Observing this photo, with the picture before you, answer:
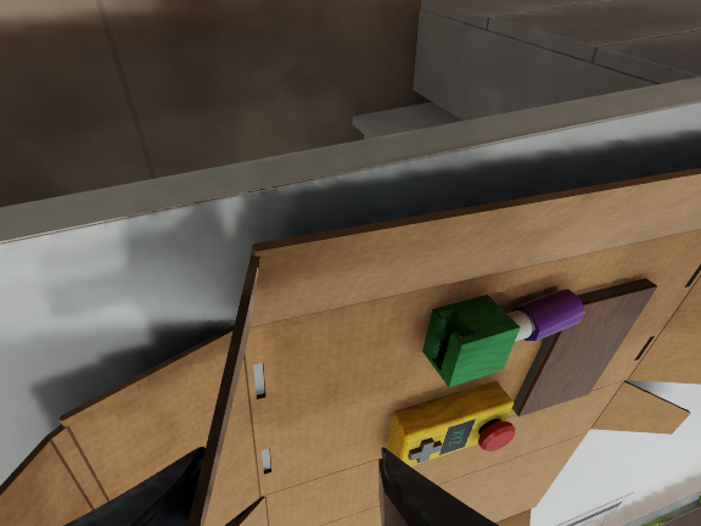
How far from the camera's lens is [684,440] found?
54.7 cm

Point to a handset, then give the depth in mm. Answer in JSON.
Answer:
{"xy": [454, 417], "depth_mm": 259}

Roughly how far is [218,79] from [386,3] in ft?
1.155

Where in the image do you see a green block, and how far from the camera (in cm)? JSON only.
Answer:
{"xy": [470, 353], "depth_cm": 20.6}

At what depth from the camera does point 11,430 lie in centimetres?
16.7

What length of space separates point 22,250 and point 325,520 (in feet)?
0.917

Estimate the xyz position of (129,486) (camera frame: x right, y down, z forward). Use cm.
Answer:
(-9.1, 9.2, 17.6)

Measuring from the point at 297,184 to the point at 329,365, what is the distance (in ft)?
0.322

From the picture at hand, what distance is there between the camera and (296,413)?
0.744 ft

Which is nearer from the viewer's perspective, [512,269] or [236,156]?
[512,269]

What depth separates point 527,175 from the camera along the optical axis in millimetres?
193

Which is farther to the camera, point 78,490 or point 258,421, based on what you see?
point 258,421

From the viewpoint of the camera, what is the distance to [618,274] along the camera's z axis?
0.263 metres

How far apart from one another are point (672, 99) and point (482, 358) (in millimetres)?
141

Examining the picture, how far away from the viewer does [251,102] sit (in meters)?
0.867

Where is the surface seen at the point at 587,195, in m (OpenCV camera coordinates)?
(0.079, -0.023, 0.159)

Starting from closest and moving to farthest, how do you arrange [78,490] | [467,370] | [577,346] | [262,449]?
[78,490]
[467,370]
[262,449]
[577,346]

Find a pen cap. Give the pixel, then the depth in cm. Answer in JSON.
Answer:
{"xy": [560, 303], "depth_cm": 23.3}

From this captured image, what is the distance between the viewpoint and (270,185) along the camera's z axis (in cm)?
15.0

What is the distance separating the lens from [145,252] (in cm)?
14.5
